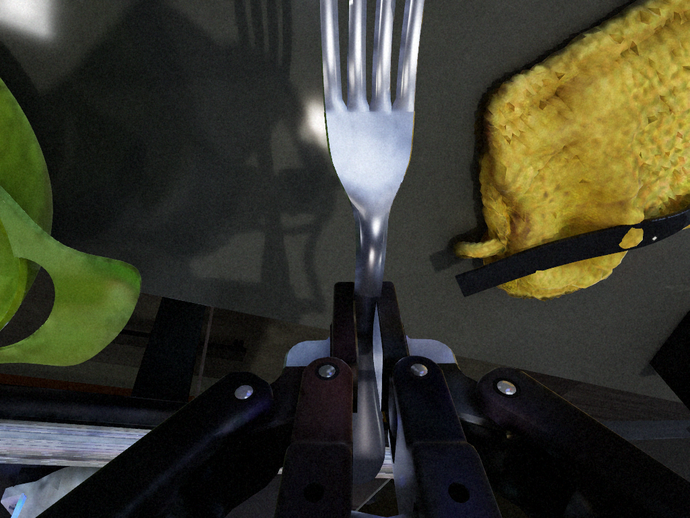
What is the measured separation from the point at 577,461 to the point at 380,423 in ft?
0.299

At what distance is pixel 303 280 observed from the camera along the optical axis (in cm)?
29.1

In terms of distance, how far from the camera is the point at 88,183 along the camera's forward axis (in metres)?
0.220

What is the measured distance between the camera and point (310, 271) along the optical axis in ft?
0.938

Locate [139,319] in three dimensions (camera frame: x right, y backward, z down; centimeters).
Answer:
(-81.4, -151.9, 23.9)

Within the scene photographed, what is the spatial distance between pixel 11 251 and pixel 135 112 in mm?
98

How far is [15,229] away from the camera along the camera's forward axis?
13.5 cm

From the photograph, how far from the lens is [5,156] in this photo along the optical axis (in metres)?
0.134

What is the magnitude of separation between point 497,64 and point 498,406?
0.197 metres

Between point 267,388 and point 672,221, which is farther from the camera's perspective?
point 672,221

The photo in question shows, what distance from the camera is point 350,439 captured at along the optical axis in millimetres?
74

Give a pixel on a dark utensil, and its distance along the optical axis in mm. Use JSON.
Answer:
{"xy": [505, 272], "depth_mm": 257}

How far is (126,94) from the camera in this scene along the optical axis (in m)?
0.194

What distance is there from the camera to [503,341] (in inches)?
14.97

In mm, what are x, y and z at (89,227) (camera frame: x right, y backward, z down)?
(-158, -237, -19)

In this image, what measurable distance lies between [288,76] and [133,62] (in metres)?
0.074

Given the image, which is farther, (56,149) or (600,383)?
(600,383)

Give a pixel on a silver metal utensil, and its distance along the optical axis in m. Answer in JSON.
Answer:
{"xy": [370, 187], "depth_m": 0.100}

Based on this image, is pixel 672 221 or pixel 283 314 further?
pixel 283 314
